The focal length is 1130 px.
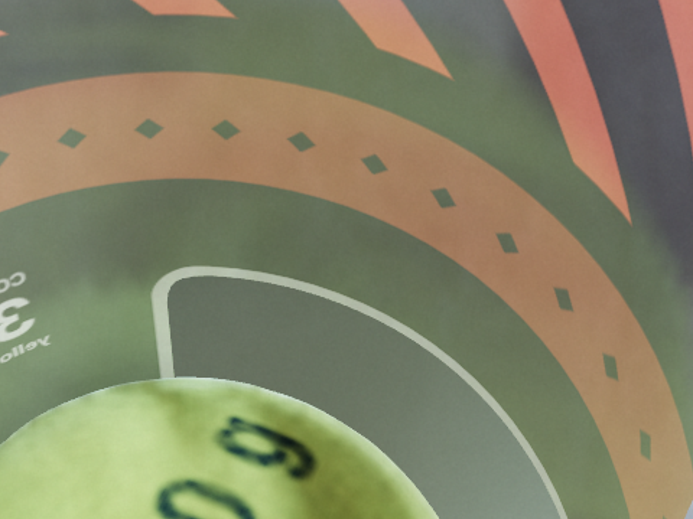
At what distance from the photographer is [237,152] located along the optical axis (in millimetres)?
107

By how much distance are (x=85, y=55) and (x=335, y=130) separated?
2.3 cm

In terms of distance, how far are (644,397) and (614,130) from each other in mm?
21

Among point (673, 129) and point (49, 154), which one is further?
point (49, 154)

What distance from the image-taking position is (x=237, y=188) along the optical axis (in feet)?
0.37

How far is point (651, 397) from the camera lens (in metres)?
0.09

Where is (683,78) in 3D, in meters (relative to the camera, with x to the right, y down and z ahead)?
(0.021, -0.011, 0.073)

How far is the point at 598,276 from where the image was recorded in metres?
0.09

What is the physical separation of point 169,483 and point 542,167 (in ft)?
0.14

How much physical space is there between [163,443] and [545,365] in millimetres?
36

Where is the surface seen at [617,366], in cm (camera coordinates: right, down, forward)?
(2.1, 0.8, 9.1)

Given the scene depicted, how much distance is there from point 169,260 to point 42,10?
0.118 feet

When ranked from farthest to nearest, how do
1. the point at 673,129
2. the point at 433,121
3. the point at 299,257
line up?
1. the point at 299,257
2. the point at 433,121
3. the point at 673,129

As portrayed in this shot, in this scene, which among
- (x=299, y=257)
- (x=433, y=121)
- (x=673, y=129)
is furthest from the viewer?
(x=299, y=257)

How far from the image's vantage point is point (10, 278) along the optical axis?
0.374 ft

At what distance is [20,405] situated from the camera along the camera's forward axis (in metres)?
0.13

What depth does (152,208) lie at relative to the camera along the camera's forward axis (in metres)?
0.11

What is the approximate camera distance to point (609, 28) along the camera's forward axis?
7.7cm

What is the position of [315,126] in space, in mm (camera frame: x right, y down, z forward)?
(-3, -12, 103)

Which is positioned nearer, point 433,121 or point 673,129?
point 673,129

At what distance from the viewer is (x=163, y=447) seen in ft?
0.35

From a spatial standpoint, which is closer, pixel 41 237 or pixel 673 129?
pixel 673 129

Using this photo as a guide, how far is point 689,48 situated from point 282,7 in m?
0.04
